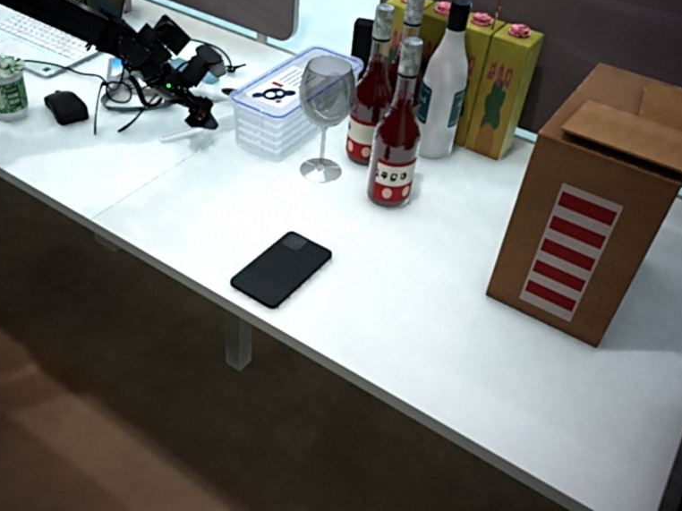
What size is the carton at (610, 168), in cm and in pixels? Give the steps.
Actual size ~ 36.8 cm
Opposite edges: (538, 320), (653, 79)
Size in pixels = sqrt((653 - 538)**2 + (320 - 79)**2) = 267 px
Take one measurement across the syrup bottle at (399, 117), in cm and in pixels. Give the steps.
Actual size ~ 29.4 cm
Opposite edges: (386, 207), (411, 36)
Size in pixels = sqrt((411 - 386)**2 + (207 - 36)**2) = 173 px
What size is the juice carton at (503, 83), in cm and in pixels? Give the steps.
Actual size ~ 25.4 cm
Opposite edges: (482, 155), (521, 24)
Size in pixels = sqrt((521 - 482)**2 + (155 - 24)**2) = 137 px
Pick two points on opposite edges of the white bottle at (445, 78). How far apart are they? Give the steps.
Actual size ~ 7.5 cm
Opposite edges: (425, 74), (466, 83)
Size in pixels = sqrt((466 - 425)**2 + (83 - 74)**2) = 42 px
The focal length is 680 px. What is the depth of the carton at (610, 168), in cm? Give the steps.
Depth = focal length * actual size / size in pixels = 680 * 36.8 / 267 = 93.7 cm
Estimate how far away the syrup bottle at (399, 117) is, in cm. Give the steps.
Depth = focal length * actual size / size in pixels = 680 * 29.4 / 173 = 115.6 cm
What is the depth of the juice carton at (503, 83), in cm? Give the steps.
Depth = focal length * actual size / size in pixels = 680 * 25.4 / 137 = 126.1 cm
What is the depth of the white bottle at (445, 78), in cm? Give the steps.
Depth = focal length * actual size / size in pixels = 680 * 7.5 / 42 = 121.4 cm
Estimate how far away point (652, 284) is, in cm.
108.9
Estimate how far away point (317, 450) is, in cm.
167.4
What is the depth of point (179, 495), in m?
1.568
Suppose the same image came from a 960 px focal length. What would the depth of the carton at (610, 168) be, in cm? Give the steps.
Depth = focal length * actual size / size in pixels = 960 * 36.8 / 267 = 132.3 cm
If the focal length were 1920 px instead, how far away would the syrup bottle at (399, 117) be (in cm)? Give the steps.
Depth = focal length * actual size / size in pixels = 1920 * 29.4 / 173 = 326.3 cm
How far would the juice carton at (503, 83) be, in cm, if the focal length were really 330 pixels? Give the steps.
Depth = focal length * actual size / size in pixels = 330 * 25.4 / 137 = 61.2 cm
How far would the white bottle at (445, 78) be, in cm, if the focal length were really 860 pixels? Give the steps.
Depth = focal length * actual size / size in pixels = 860 * 7.5 / 42 = 153.6 cm
